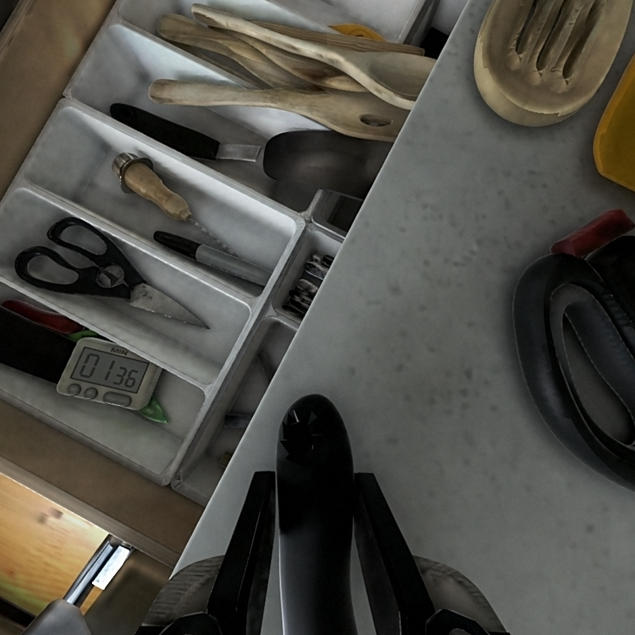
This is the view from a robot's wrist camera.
Which one is more distant from the lens: the black scissors near (148, 300) or the black handled utensil near (325, 582)? The black scissors is the farther one.
How far away from the viewer does the wooden stirring spoon near (387, 82) sit, in cm? That's 18.3 centimetres.
Tell me the distance between pixel (155, 275) and the black scissors near (148, 300). Report lengths in cm. I'd say 3.2 centimetres.
What is the Euclidean distance between the wooden stirring spoon near (387, 82) and the black handled utensil near (325, 582), in cm? I'd say 30.2 centimetres.
Is pixel (510, 602) nearer the camera than pixel (207, 32) is? yes
Work out how far the black slab near (3, 347) is from the camera's viewpoint. Report lengths in cm. Depth: 20.9 centimetres.
